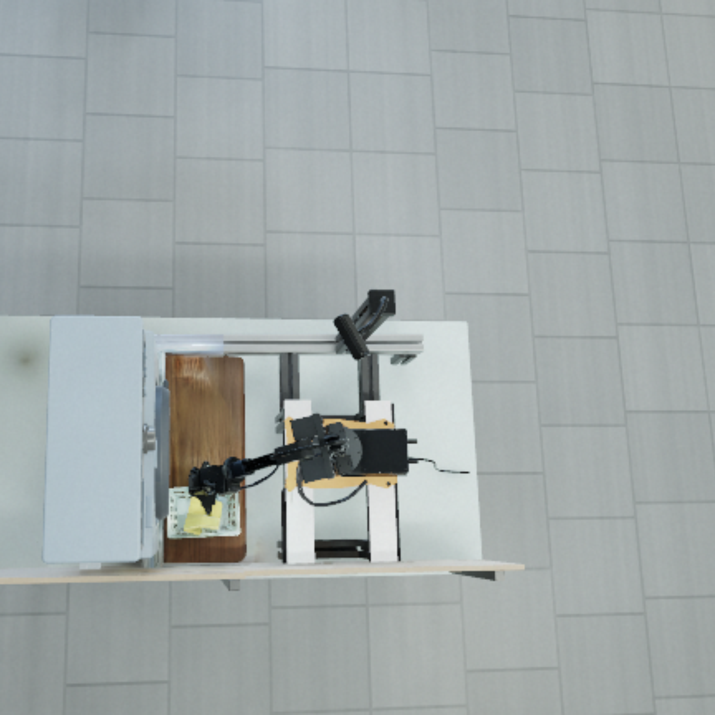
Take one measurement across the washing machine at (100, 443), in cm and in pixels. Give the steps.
Actual span: about 37.5 cm
Edges: (100, 316), (100, 562)
Apparent span = 562 - 316 = 246 px
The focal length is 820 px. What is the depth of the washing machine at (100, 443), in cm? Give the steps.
Distance = focal length * actual span / apparent span = 820 * 37.5 / 246 = 125.0 cm
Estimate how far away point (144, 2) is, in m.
2.897
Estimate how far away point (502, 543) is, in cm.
265.5
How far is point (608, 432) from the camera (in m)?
2.771
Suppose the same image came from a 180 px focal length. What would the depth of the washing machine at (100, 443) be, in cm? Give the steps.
Distance = focal length * actual span / apparent span = 180 * 37.5 / 246 = 27.4 cm
